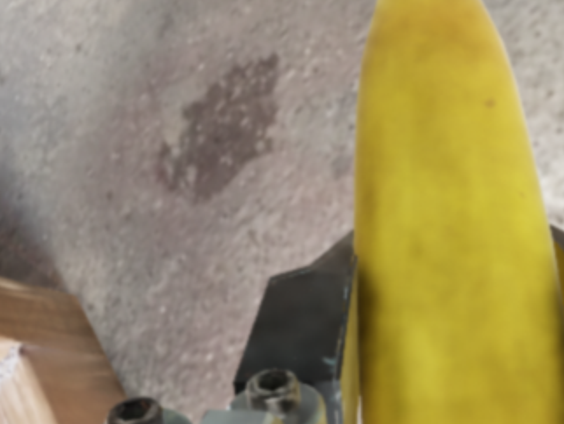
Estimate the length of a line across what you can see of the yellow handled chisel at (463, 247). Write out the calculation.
Real size ~ 3.0 cm
Opposite edges: (354, 253), (553, 243)
Apparent size = sqrt((553 - 354)**2 + (253 - 243)**2) = 199 px
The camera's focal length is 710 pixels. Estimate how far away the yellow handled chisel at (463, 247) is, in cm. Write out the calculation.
Distance from the camera = focal length * real size / apparent size = 710 * 3.0 / 199 = 10.7 cm
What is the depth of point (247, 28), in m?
0.46
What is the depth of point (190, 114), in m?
0.47
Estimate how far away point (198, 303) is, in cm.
43.0
